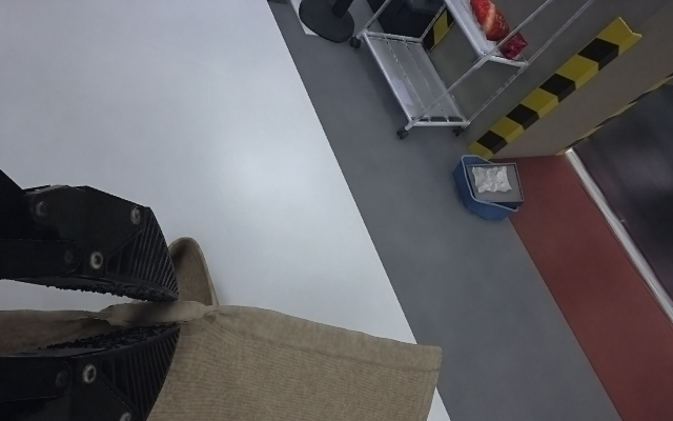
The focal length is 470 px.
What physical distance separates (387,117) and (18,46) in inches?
67.23

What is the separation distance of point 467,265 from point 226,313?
173.1 centimetres

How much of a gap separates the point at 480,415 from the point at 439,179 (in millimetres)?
947

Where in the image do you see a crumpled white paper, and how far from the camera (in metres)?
(491, 184), 2.044 metres

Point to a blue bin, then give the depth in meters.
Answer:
(468, 201), 1.986 meters

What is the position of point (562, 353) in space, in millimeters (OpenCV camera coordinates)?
(893, 564, 1859)

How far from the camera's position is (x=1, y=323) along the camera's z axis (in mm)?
172

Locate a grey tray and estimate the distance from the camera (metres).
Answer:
(508, 202), 2.021 metres

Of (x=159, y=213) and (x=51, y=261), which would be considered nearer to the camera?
(x=51, y=261)

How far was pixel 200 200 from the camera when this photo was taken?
48.8cm

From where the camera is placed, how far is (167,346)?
17.6 cm

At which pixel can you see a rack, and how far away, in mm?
(413, 104), 2075 mm

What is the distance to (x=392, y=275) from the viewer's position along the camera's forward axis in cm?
163.1

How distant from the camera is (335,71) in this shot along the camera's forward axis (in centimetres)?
205.9

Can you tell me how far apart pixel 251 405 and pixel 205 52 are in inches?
19.14

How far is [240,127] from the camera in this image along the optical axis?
0.56 meters

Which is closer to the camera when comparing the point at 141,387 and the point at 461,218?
the point at 141,387

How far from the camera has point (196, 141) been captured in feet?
1.71

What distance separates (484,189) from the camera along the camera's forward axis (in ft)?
6.68

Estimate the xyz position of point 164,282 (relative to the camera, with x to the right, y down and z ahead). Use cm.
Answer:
(-6.5, 2.7, 17.7)

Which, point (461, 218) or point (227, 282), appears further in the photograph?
point (461, 218)
